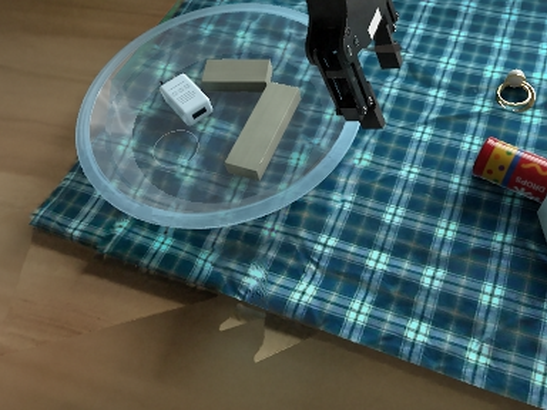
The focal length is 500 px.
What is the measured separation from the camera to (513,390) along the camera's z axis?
0.925ft

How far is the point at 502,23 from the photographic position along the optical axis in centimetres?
43.7

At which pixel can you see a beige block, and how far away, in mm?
(269, 111), 403 mm

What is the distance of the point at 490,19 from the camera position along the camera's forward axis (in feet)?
1.449

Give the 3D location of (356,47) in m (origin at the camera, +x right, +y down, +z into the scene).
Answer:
(0.048, -0.090, 0.281)

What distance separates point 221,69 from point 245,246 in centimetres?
16.9

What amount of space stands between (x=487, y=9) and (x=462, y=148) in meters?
0.165

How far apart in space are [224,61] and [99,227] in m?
0.176

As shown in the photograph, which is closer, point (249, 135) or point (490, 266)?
point (490, 266)

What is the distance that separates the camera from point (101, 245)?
380 mm

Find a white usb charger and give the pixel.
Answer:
[188,98]

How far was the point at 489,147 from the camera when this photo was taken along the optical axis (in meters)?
0.335

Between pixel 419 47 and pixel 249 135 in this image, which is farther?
pixel 419 47

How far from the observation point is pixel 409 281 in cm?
32.7

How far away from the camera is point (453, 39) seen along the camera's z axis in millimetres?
435

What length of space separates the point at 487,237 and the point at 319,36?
17.7 centimetres

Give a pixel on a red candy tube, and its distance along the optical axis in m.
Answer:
[546,177], 0.318 m

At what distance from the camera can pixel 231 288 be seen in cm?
34.5

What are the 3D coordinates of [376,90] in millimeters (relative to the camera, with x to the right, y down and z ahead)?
(88, -98, 418)

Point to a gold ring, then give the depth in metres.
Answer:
(517, 80), 0.385 metres

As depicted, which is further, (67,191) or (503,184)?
(67,191)
